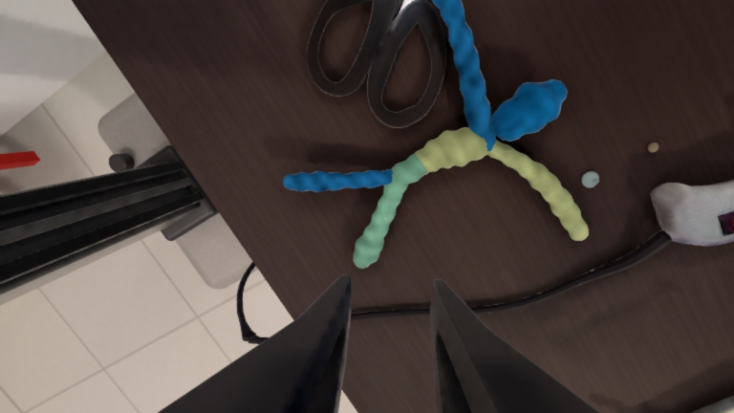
1. In this picture, how far from the camera is pixel (x=169, y=26) in cm?
About 18.6 cm from the camera.
2. Does the scissors at (x=379, y=36) sit beyond the 37 cm mark from the camera? (Y/N)
N.
3. Distance between the black glue gun cord at (x=600, y=272) and the scissors at (x=379, y=36) please
Use cm.
That's roughly 16.0 cm.
